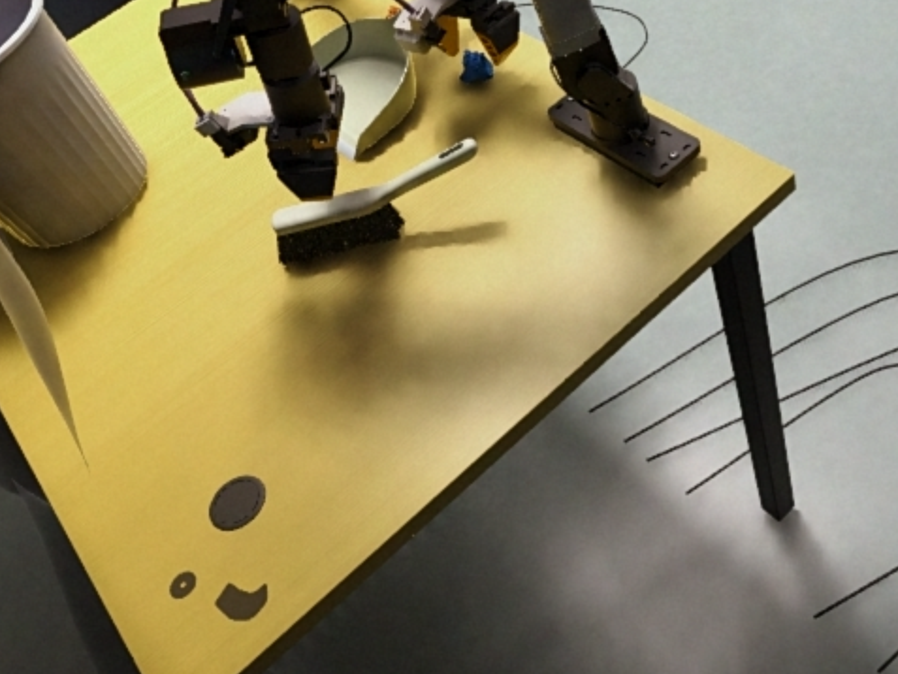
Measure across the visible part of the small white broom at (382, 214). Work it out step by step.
True size ≈ 6.6 cm
Edges: (372, 186), (391, 238)
Apparent size = √((391 - 372)² + (238 - 186)²) = 55 px
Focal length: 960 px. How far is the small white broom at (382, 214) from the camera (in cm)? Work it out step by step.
Distance from the camera = focal length · true size / apparent size = 960 · 6.6 / 55 = 115.2 cm
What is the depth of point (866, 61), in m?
2.20
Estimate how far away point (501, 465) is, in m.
1.76
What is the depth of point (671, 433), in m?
1.72
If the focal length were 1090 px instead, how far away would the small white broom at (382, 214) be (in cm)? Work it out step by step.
Distance from the camera = focal length · true size / apparent size = 1090 · 6.6 / 55 = 130.8 cm
